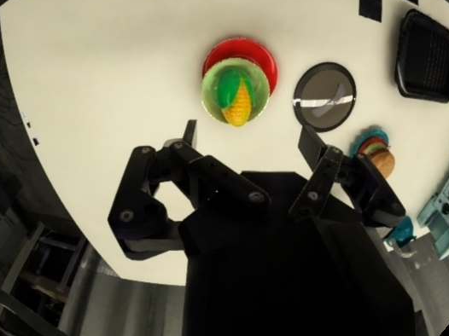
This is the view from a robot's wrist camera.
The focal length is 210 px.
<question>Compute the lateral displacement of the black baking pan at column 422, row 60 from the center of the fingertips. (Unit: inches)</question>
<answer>Right: 14.2 inches.</answer>
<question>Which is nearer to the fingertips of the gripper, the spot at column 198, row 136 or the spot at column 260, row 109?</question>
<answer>The spot at column 260, row 109.</answer>
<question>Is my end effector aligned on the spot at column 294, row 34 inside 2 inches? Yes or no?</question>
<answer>No.</answer>
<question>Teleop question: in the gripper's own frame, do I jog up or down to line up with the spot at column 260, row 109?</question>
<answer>Down.</answer>
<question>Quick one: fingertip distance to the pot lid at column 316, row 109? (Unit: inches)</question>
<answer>About 6.3 inches.</answer>
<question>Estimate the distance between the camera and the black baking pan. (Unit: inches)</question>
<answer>About 8.7 inches.</answer>
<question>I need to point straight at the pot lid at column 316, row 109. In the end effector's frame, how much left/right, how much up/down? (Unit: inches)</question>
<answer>Right: 4.7 inches, down: 0.8 inches.</answer>
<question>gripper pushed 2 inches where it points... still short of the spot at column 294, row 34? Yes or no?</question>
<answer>Yes.</answer>
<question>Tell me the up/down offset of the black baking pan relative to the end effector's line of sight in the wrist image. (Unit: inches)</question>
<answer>Up: 3.7 inches.</answer>
